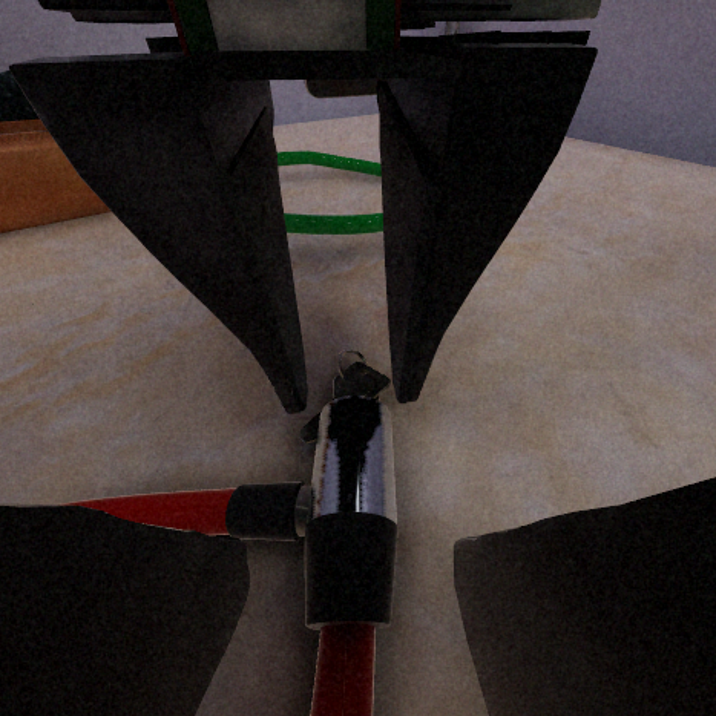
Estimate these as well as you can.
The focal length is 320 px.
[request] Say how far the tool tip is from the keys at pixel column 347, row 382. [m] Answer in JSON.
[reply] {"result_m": 0.061}
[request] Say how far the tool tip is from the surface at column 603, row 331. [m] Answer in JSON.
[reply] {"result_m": 0.169}
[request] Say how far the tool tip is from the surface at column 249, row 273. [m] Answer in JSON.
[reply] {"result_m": 0.058}
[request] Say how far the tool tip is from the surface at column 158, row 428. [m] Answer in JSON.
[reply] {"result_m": 0.096}
